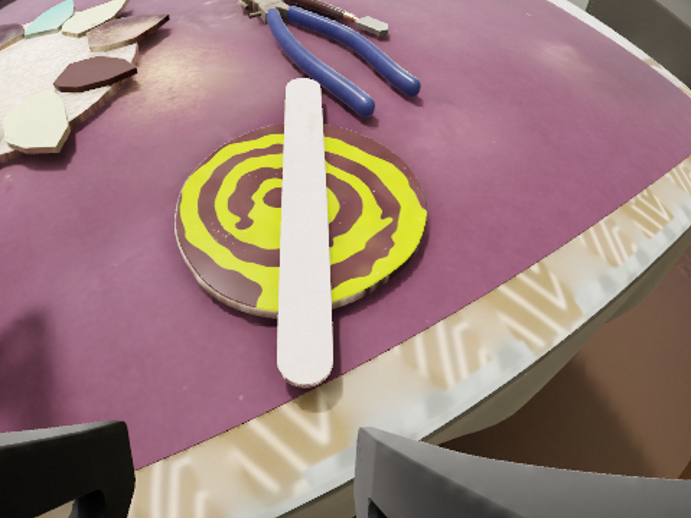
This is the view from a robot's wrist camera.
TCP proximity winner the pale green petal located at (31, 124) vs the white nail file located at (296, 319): the white nail file
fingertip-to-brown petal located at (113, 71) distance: 265 millimetres
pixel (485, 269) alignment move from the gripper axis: right 95 millimetres and up 17 millimetres
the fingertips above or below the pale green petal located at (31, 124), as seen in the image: below
